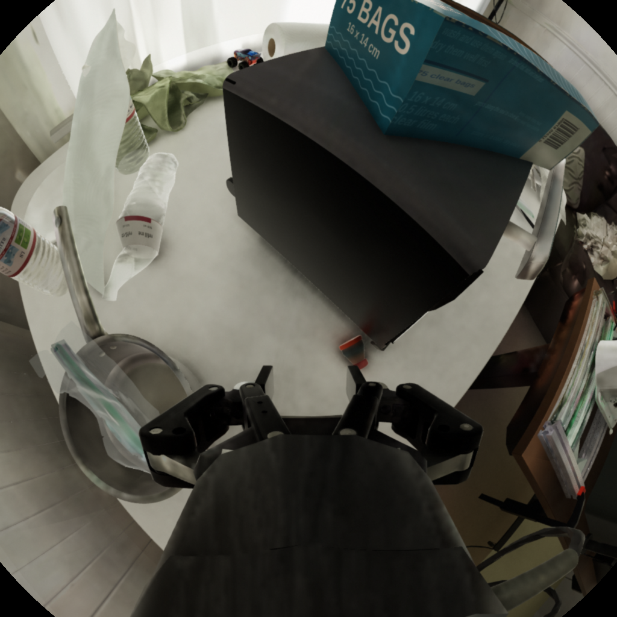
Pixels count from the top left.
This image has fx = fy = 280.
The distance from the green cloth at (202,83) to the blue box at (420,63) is 0.482 m.
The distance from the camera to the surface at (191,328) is 0.289 m.
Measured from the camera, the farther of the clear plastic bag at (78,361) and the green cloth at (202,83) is the green cloth.
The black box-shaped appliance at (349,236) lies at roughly 0.180 m from the camera.
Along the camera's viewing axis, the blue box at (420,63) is 0.082 m out.
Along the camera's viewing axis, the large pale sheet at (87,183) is 0.217 m out.
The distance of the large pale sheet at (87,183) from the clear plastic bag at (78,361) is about 0.205 m.
